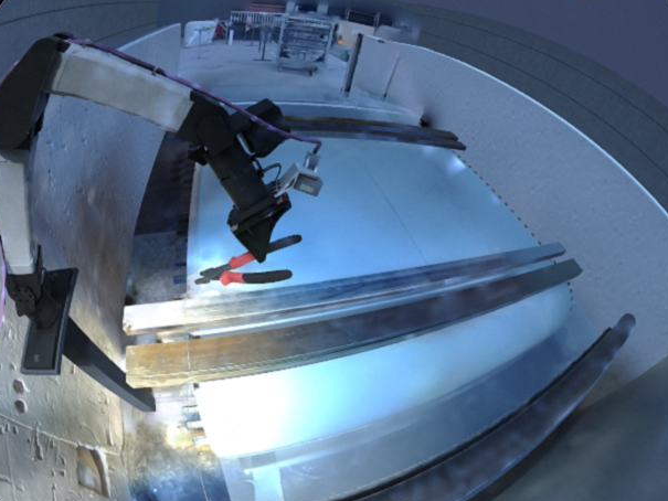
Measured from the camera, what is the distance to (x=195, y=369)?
434mm

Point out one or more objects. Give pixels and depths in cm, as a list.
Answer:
- long dark metal bar (433, 141): 136.8 cm
- red handled pliers (219, 270): 46.1 cm
- brown pipe (438, 486): 30.8 cm
- long grey beam (335, 289): 61.9 cm
- flat panel (416, 411): 48.7 cm
- metal beam (351, 123): 127.2 cm

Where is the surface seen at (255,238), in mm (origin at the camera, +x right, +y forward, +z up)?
(-125, 450, 19)

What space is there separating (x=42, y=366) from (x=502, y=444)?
0.784 meters

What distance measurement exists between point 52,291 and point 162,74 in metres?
0.438

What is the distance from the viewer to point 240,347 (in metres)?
0.482

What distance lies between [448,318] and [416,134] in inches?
44.08

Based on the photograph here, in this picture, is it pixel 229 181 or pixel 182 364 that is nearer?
pixel 229 181

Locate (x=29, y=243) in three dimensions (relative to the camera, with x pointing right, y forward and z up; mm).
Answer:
(-415, 238, 13)

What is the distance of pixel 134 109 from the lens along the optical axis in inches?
9.68

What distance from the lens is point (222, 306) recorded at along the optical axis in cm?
53.6

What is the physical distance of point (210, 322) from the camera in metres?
0.519

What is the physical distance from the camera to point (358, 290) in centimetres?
62.8

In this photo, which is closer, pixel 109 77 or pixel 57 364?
pixel 109 77

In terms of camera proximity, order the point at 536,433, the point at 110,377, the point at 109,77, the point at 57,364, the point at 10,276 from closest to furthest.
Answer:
the point at 109,77, the point at 10,276, the point at 57,364, the point at 536,433, the point at 110,377

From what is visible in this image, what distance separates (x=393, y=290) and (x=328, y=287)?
0.152 metres

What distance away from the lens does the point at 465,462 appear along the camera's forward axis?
1.117ft

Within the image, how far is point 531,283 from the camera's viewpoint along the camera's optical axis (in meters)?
0.762
